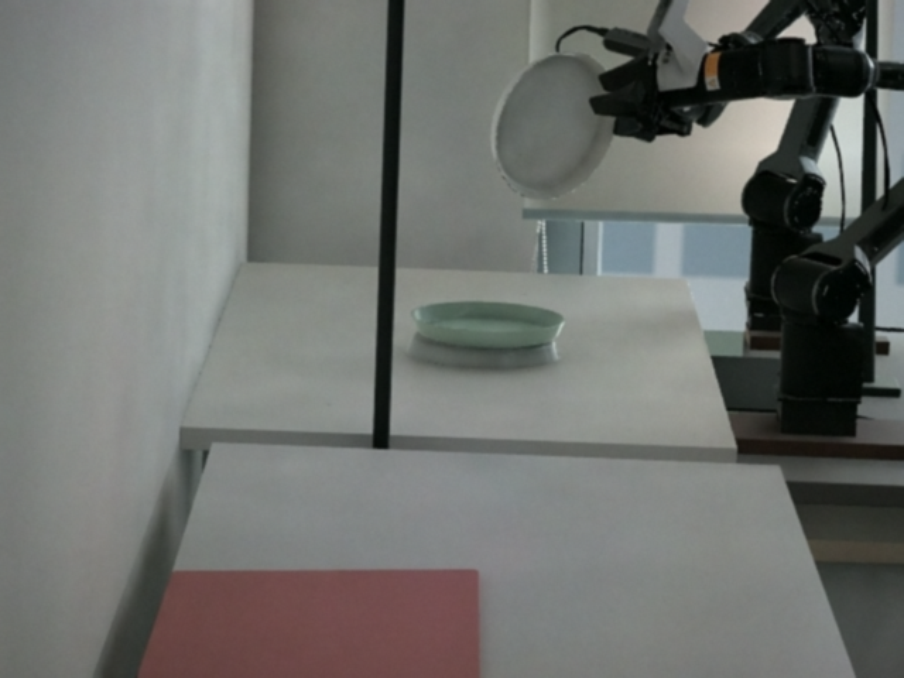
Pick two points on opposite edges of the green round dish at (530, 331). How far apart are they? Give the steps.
Physical size: about 17.4 cm
Edge pixels: (414, 320), (560, 328)
Size in pixels = sqrt((560 - 414)^2 + (328 - 320)^2) = 146 px
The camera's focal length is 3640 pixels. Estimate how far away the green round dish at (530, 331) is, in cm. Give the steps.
Distance = focal length * physical size / size in pixels = 3640 * 17.4 / 146 = 433.8 cm
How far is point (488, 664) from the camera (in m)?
3.076
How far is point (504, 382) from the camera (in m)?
4.216
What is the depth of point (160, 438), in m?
3.672
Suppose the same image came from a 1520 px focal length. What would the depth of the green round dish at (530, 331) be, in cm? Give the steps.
Distance = focal length * physical size / size in pixels = 1520 * 17.4 / 146 = 181.2 cm
